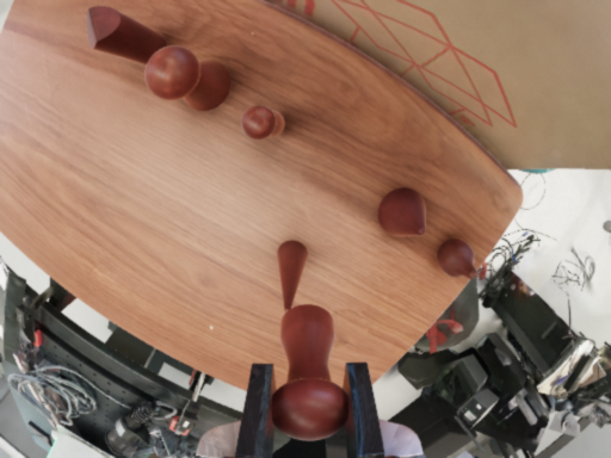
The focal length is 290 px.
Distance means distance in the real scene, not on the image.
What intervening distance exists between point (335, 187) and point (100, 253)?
0.228m

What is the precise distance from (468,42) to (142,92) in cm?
22.8

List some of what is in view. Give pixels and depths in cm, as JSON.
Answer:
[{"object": "dark red large pawn", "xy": [170, 74], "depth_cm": 11.7}, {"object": "dark red short cone", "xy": [394, 206], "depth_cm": 20.0}, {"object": "dark red short pawn", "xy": [312, 394], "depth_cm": 7.7}, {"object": "dark red tall thin cone", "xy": [288, 261], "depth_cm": 19.9}, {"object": "dark red tall cylinder", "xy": [117, 36], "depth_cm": 11.4}]

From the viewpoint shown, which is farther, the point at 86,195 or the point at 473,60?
the point at 86,195

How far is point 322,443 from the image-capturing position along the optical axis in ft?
2.475

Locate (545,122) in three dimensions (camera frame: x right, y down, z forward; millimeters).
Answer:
(155, -69, 132)

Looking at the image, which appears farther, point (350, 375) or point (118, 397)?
point (118, 397)

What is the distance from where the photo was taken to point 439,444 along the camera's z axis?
3.503ft

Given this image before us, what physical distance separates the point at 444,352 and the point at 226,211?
4.329 feet

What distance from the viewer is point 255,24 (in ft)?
0.552

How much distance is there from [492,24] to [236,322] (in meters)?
0.292

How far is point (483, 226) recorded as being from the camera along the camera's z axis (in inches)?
8.72

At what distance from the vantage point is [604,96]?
0.253 ft

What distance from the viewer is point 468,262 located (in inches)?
7.81

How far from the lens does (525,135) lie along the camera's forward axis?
0.524ft

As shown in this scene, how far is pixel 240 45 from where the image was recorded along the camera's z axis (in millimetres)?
174

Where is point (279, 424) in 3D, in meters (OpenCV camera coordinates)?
(-0.008, 0.062, 0.077)

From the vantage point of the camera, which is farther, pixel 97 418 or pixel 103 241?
pixel 97 418
